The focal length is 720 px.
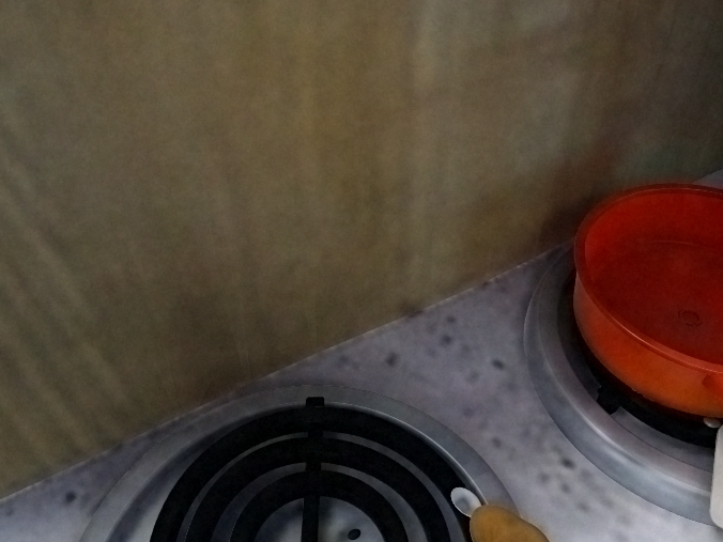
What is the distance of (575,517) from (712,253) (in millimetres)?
120

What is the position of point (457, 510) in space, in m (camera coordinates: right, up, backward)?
(0.028, -0.069, -0.208)

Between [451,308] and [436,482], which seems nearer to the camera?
[436,482]

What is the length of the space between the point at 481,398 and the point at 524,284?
0.061 meters

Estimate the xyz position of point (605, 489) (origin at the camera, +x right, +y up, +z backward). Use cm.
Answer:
(7.9, -7.0, -22.9)

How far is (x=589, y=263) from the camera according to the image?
26.5 cm

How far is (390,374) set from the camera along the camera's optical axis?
10.38 inches

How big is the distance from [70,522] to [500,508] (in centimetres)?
13.6

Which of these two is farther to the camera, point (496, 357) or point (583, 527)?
point (496, 357)

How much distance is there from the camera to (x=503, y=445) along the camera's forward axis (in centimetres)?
24.2

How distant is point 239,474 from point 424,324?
0.314 ft

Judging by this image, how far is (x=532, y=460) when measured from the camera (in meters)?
0.237

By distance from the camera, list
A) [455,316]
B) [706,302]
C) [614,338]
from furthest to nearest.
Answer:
[455,316]
[706,302]
[614,338]

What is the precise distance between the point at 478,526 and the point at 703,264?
0.518 ft

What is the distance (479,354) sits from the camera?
0.883ft

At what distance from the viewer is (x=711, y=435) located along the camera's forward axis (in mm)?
221

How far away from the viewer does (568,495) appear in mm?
228

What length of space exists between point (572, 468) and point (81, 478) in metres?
0.158

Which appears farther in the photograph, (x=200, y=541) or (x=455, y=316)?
(x=455, y=316)

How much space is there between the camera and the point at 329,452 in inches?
8.72

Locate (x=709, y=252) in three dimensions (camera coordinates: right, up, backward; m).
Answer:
(0.137, 0.007, -0.272)

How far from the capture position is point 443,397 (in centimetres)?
25.6

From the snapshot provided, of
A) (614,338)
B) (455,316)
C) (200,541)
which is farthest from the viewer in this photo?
(455,316)
